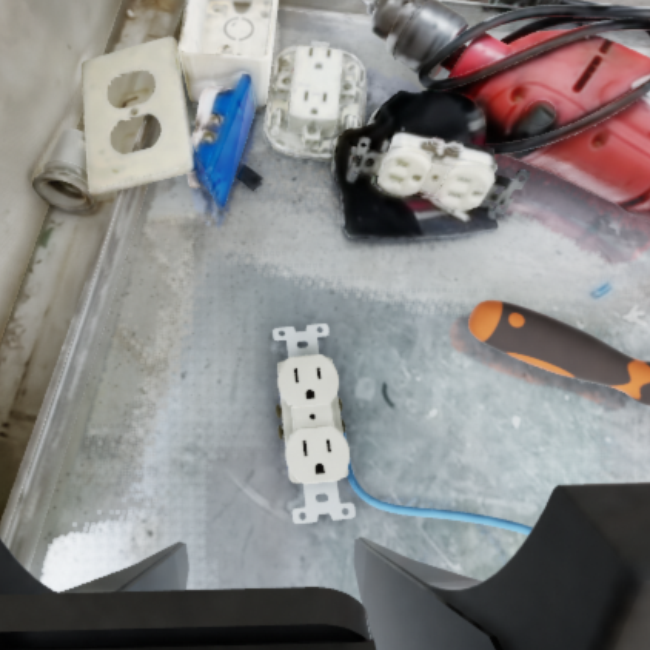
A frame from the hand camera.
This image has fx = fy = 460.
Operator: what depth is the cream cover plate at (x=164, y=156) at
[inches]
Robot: ~11.7 inches
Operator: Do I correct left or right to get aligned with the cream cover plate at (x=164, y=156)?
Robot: Left
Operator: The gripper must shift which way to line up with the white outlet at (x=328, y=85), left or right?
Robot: Right
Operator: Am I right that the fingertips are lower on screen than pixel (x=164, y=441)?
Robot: Yes
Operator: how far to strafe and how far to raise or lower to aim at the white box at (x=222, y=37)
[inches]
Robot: Left 1.3 inches, then up 7.1 inches
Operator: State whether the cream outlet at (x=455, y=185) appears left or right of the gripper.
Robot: Right
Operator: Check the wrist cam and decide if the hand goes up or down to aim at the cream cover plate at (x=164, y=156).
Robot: Up
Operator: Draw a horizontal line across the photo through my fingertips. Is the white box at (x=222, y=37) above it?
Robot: Yes
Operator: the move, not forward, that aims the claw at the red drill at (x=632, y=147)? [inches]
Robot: Right 8.7 inches, then up 4.2 inches
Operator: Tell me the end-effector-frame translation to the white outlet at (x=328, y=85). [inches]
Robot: Right 1.8 inches, then up 5.7 inches, then forward 10.0 inches
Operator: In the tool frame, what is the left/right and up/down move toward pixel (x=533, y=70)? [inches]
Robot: Right 6.5 inches, then up 5.9 inches
